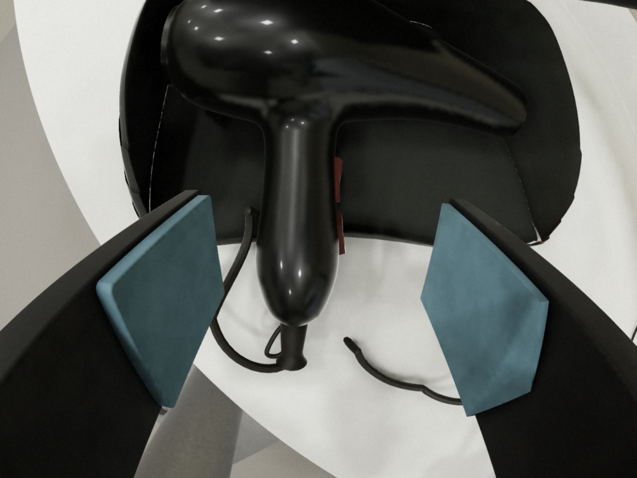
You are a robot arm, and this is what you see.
(1) Depth to the spot at pixel <288, 362>, please. (Unit: cm) No need to be exact. Say it as you would aloud.
Solution: Fifteen centimetres
(2) Depth to the black hair dryer power cord @ <219, 336>, please. (Unit: cm) No need to be exact. Say it as you would aloud.
Solution: Fourteen centimetres
(3) Depth to the spot at pixel <299, 385>, please. (Unit: cm) No need to be exact. Say it as you would aloud.
Solution: Eighteen centimetres
(4) Depth to the spot at pixel <151, 192>, please. (Unit: cm) No need to be exact. Say it as you would aloud.
Solution: Sixteen centimetres
(5) Depth to the spot at pixel <239, 292>, please. (Unit: cm) No need to be exact. Say it as you would aloud.
Solution: Seventeen centimetres
(6) Depth to the spot at pixel <316, 197>, please. (Unit: cm) No need to be exact. Say it as you would aloud.
Solution: Twelve centimetres
